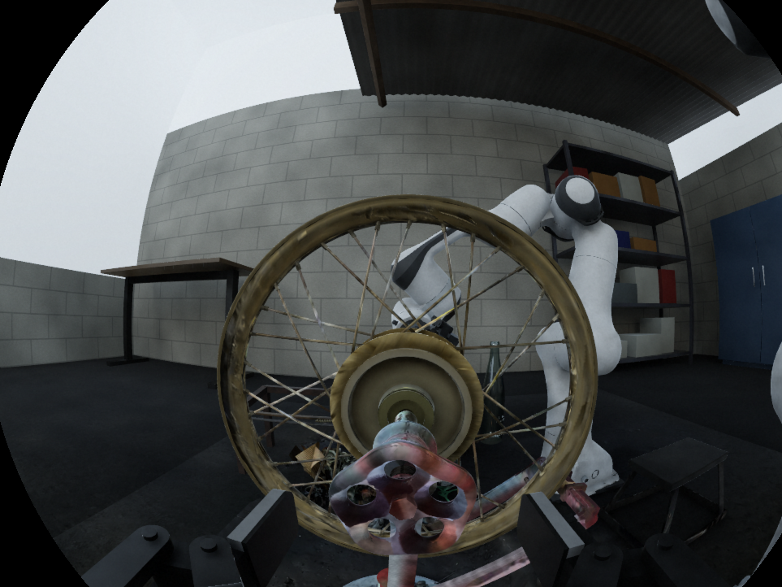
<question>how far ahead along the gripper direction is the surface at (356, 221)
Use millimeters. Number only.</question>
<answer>149</answer>
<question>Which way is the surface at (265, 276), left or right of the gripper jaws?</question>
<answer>left</answer>
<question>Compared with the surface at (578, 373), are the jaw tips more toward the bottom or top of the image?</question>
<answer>bottom</answer>
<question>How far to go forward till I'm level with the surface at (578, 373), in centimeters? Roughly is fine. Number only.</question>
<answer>16</answer>
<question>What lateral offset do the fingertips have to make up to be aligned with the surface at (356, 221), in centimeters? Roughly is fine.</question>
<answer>5 left</answer>
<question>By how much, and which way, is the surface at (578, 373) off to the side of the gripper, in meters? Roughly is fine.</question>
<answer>0.16 right</answer>
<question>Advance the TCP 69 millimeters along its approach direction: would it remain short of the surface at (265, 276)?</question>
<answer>yes</answer>
